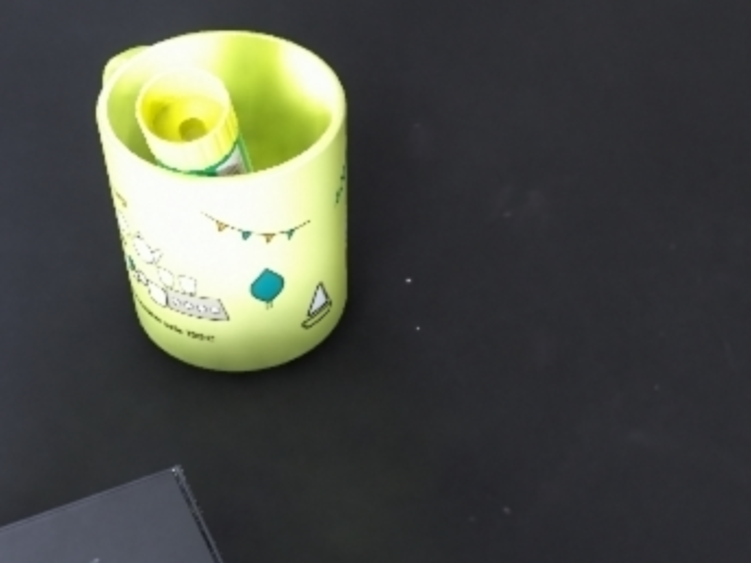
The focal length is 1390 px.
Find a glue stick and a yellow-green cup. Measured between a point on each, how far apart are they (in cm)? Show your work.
Glue stick: pixel (197, 103), depth: about 46.8 cm
Yellow-green cup: pixel (208, 247), depth: about 48.1 cm
Difference across the image: about 4.7 cm
Depth difference = 48.1 - 46.8 = 1.3 cm
Straight-line distance = sqrt(difference across the image^2 + depth difference^2) = sqrt(4.7^2 + 1.3^2) = 4.9 cm
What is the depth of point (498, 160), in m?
0.622
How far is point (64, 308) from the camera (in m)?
0.550
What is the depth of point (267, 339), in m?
0.521
